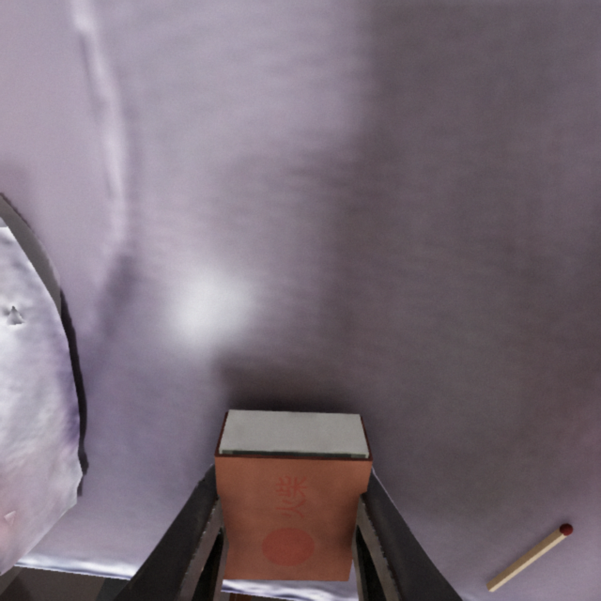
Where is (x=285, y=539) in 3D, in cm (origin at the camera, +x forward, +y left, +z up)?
(8.4, 0.4, -6.1)

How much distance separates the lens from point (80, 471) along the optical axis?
0.099 metres

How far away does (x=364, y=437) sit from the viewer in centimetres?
7.7

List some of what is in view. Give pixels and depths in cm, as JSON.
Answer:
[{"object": "wooden match", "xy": [523, 561], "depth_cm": 11.8}, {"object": "orange brown matchbox", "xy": [275, 516], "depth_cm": 8.0}]

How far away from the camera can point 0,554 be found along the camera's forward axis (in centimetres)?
7.9

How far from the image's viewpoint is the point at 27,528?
0.282 feet

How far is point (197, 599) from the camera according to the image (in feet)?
0.239

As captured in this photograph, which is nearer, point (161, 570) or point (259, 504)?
point (161, 570)

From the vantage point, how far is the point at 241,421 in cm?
8.0

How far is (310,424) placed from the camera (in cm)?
8.0

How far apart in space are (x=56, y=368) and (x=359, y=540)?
0.279ft

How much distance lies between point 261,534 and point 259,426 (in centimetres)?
2.9

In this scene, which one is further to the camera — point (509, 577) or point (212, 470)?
point (509, 577)

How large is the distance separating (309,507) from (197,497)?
26 millimetres

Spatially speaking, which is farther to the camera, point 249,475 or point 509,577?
point 509,577

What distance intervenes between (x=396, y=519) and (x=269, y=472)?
0.028 m

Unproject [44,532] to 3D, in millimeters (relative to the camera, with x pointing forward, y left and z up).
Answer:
(94, 73, -66)

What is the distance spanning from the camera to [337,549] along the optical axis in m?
0.086
